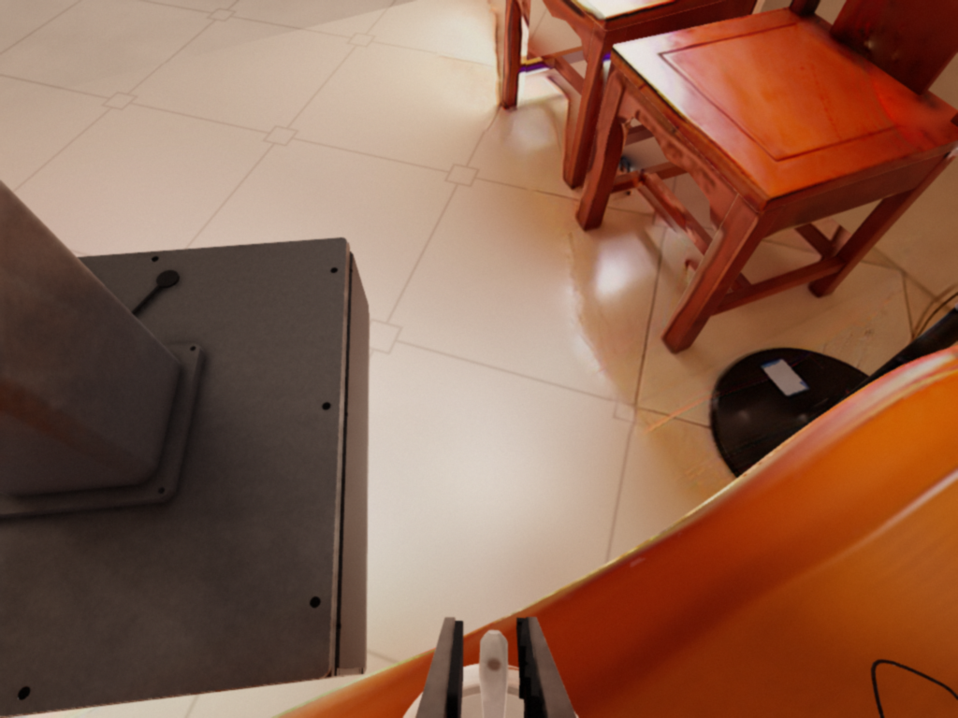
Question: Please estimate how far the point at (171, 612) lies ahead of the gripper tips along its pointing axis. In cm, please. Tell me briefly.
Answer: Around 29.1 cm to go.

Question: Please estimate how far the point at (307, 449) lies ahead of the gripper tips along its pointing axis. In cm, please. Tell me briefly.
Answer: Around 36.0 cm to go.

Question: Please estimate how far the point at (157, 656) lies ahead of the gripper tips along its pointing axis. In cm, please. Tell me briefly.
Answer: Around 27.6 cm to go.

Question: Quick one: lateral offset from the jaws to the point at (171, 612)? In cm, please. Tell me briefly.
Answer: Best guess: 28.4 cm to the left.

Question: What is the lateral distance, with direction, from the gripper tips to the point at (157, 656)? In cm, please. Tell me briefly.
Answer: 28.6 cm to the left or so.

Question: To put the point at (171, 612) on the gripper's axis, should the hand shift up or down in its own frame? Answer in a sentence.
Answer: You'd move down.

